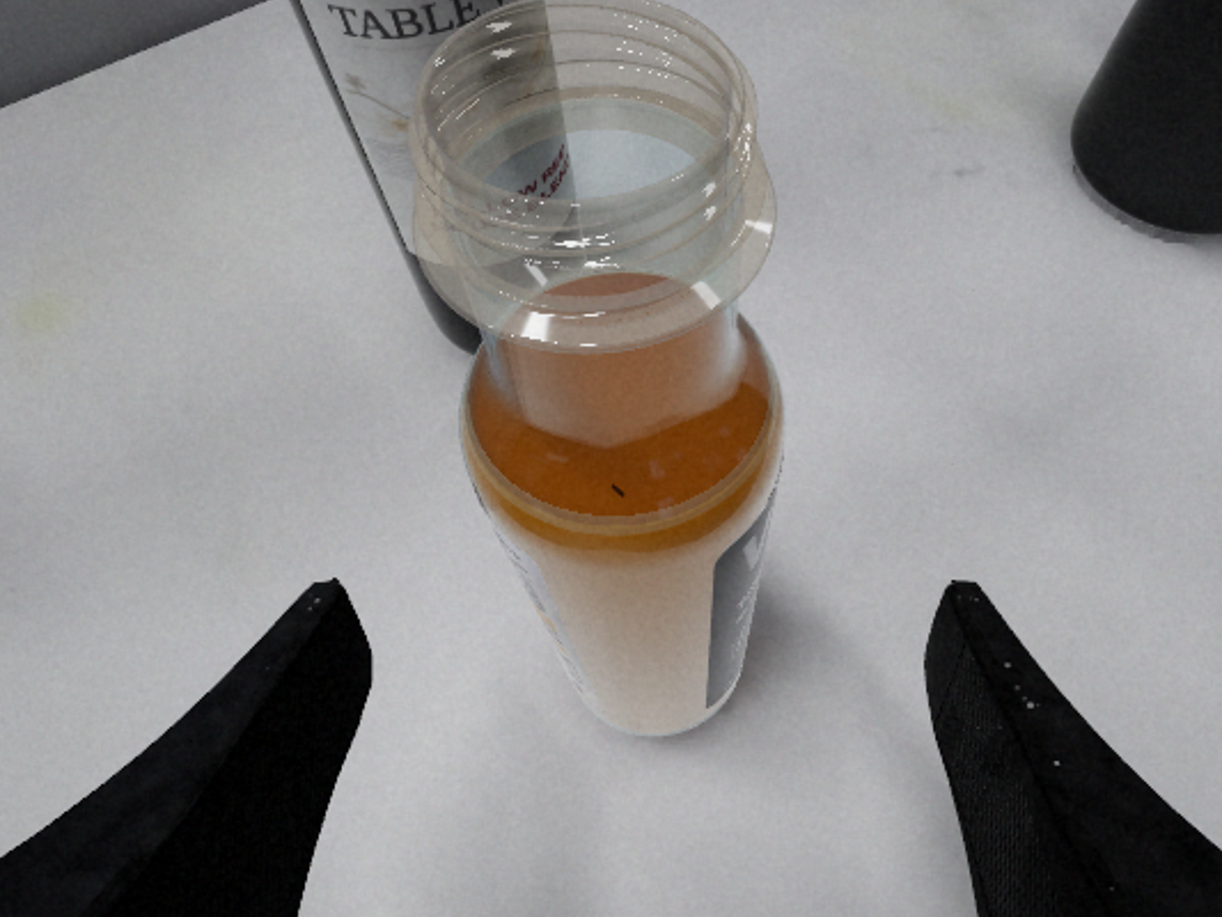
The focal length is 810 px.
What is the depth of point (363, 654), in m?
0.142
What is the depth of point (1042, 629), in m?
0.251
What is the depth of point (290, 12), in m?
0.393
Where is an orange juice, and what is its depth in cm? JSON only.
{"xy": [656, 198], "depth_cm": 7.4}
